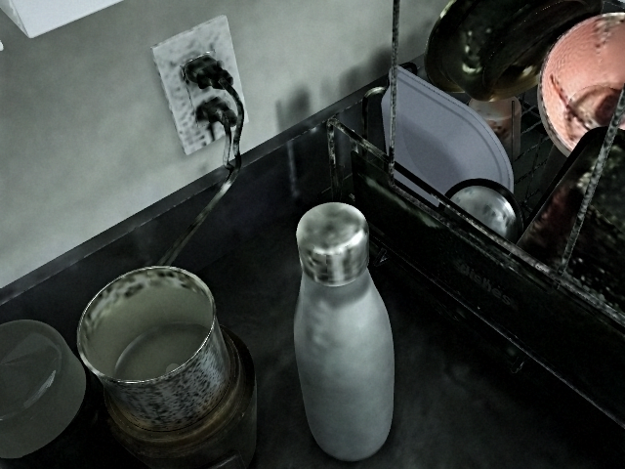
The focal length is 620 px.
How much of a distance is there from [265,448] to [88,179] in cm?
28.0

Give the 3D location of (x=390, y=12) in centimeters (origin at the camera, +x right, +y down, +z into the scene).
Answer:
(8.3, -23.7, 66.3)

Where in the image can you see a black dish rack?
[485,288]

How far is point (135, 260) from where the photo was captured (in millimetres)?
608

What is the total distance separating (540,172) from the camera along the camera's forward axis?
70.4 centimetres

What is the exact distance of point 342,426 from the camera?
0.464m

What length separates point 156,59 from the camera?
0.514m

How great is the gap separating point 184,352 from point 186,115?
22.4 cm

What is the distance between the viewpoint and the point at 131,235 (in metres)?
0.587

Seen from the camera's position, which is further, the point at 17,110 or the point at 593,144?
the point at 17,110

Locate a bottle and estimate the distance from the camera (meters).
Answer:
(354, 320), 0.382 meters

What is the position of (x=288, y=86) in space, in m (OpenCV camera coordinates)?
(-0.024, -0.150, 0.630)

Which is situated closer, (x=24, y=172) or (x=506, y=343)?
(x=24, y=172)

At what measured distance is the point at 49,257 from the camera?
0.563 m

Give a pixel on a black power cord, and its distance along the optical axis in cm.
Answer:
[202,76], 52.6 cm

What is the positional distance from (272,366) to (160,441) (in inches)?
7.39

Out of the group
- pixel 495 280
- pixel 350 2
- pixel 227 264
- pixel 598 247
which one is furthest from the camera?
pixel 227 264

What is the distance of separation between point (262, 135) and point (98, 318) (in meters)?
0.294

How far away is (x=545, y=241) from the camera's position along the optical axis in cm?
43.1

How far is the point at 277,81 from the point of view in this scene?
0.617 metres
